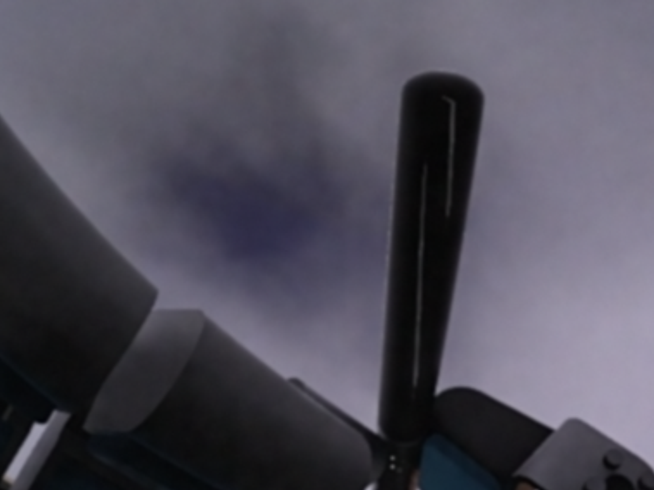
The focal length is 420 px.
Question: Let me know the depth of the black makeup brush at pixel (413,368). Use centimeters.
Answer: 6.9 centimeters

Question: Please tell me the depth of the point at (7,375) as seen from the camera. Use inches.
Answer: 1.1 inches

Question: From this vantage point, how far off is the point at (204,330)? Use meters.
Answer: 0.035 meters

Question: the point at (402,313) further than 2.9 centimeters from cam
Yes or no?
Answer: yes

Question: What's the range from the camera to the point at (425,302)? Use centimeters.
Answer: 6.2 centimeters

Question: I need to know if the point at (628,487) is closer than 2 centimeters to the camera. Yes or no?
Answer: no

